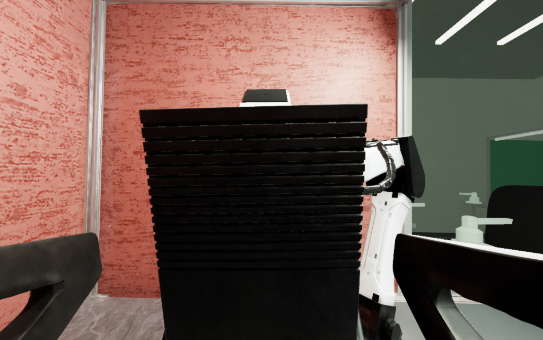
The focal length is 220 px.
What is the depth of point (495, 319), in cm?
57.4
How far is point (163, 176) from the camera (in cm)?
6.9
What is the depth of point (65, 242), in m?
0.057
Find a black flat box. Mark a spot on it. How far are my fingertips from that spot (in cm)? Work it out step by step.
Where the fingertips would meet: pixel (248, 259), depth ≈ 6.8 cm
Black flat box: pixel (281, 215), depth ≈ 6.9 cm
Forward = object depth - fingertip depth = 6.9 - 6.8 = 0.1 cm
Right of the fingertips ≈ 1.0 cm
Down from the fingertips ≈ -1.3 cm
Distance = √(forward² + right² + down²) = √(0.1² + 1.0² + (-1.3)²) = 1.6 cm
